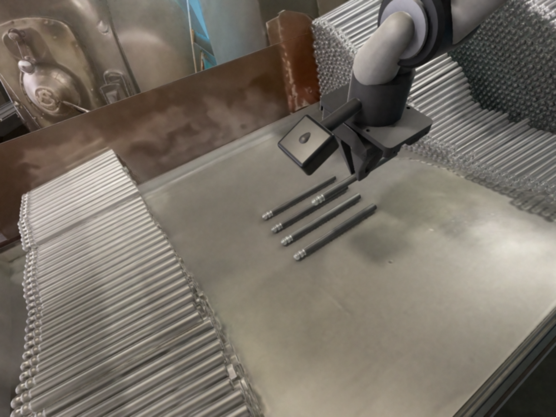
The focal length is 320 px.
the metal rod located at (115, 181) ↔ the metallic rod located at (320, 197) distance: 0.28 meters
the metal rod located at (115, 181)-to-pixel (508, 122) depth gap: 0.10 meters
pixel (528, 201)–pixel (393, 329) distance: 0.26 meters
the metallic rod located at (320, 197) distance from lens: 0.38 meters
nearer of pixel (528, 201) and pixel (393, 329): pixel (393, 329)
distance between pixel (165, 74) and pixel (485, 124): 0.83 meters
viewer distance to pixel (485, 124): 0.52 meters
